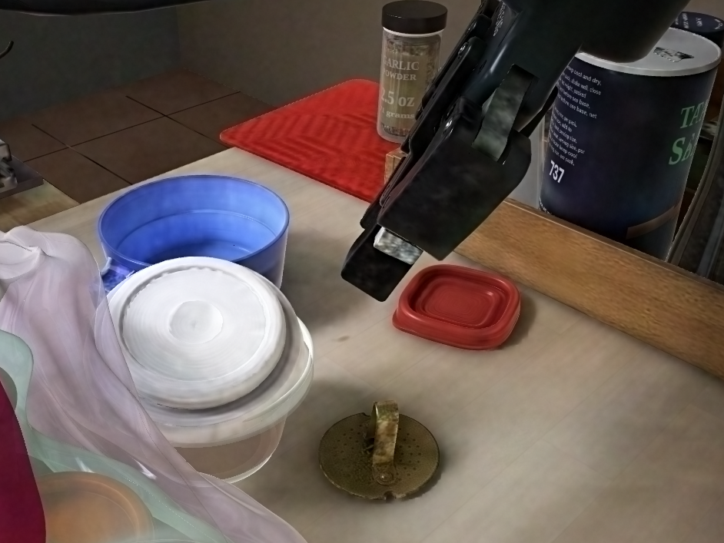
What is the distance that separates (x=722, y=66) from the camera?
0.77 metres

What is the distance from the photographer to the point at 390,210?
291 mm

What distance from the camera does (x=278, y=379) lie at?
0.38 meters

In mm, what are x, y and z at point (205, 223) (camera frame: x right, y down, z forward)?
(-101, -31, 568)

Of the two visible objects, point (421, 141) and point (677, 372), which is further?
point (677, 372)

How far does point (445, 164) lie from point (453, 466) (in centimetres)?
20.1

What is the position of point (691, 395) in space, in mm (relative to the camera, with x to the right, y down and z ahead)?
(176, 66, 468)

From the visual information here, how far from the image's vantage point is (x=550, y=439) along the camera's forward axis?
43.7 cm

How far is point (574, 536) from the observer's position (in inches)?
15.23

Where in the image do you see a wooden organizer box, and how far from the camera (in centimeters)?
[586, 263], 51.0 centimeters

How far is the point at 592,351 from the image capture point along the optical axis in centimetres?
49.7

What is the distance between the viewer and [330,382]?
1.542 feet

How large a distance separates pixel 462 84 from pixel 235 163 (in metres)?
0.41

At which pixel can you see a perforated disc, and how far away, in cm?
[390, 437], 40.9 cm

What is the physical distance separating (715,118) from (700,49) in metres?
0.19

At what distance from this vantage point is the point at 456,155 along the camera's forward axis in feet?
0.85

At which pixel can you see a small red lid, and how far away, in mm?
(453,299), 527 mm

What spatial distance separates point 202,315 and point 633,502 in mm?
214

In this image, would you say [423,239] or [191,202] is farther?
[191,202]

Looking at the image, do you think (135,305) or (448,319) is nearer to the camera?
(135,305)
